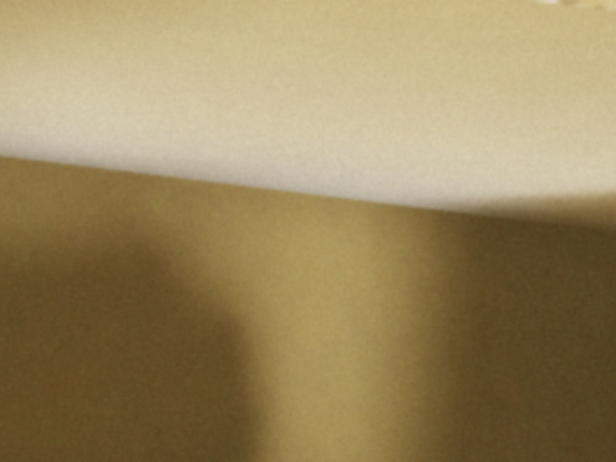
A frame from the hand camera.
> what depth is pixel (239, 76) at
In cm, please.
8.2
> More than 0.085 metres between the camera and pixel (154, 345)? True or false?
True
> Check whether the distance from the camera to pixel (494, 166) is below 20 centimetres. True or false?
True
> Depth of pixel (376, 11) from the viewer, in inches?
2.4
